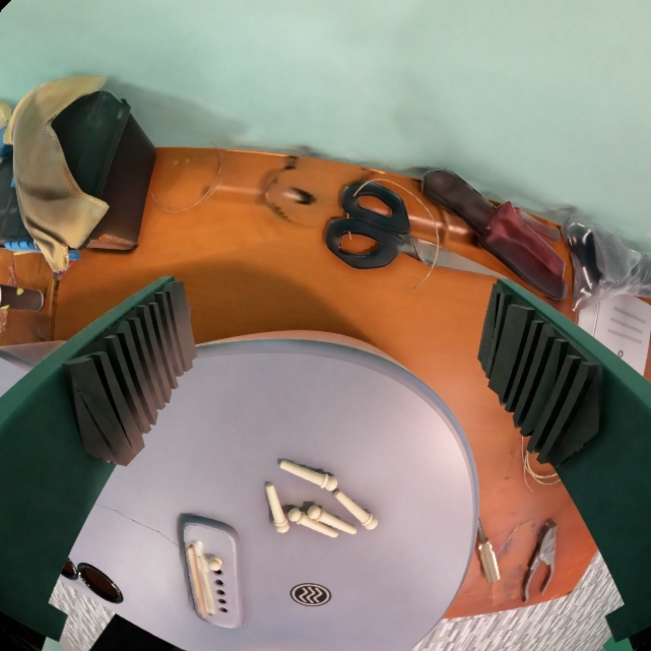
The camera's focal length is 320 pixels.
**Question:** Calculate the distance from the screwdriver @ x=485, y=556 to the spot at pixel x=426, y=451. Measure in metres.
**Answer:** Roughly 0.208 m in a straight line.

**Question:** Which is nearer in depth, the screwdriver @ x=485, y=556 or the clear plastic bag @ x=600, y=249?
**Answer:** the clear plastic bag

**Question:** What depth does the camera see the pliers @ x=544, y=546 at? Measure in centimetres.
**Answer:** Approximately 22.7 cm.

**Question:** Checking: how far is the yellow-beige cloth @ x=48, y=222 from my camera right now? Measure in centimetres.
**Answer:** Looks like 13.2 cm.

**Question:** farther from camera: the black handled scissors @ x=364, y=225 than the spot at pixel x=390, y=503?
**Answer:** yes

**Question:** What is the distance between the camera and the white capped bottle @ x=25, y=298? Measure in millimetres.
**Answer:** Close to 222 mm.

